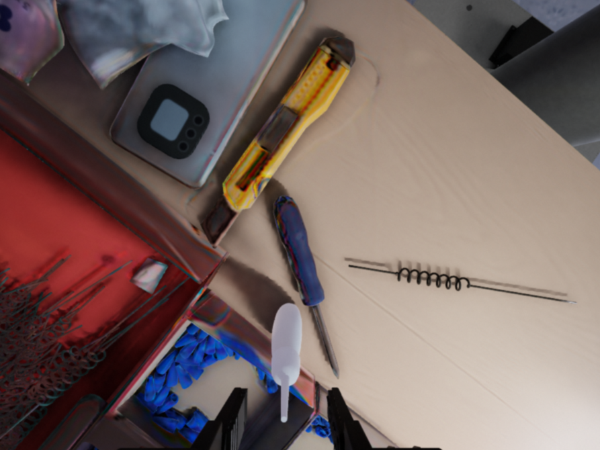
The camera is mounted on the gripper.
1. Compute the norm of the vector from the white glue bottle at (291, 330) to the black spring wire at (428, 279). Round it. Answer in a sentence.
The real-world distance between the white glue bottle at (291, 330) and the black spring wire at (428, 279) is approximately 12cm.
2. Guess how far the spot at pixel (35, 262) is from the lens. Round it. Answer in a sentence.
The z-distance from the camera to the spot at pixel (35, 262) is 21cm.
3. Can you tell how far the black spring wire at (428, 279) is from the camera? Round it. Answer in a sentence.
From the lens, the black spring wire at (428, 279) is about 21cm away.
